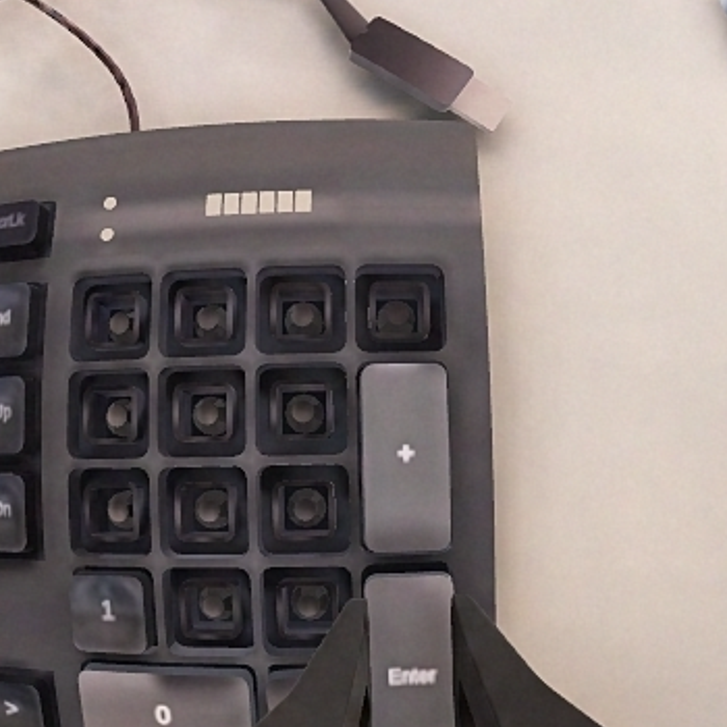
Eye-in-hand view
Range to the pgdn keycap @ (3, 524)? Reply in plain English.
About 11.2 centimeters.

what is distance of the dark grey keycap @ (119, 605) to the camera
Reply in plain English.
Roughly 11.0 centimeters from the viewpoint.

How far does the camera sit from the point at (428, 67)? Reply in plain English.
About 14.9 centimeters.

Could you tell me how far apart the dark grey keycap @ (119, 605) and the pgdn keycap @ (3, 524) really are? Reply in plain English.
roughly 2.9 centimeters

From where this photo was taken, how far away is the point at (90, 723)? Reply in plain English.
Around 10.5 centimeters.

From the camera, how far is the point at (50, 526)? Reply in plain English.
11.6 centimeters, roughly.

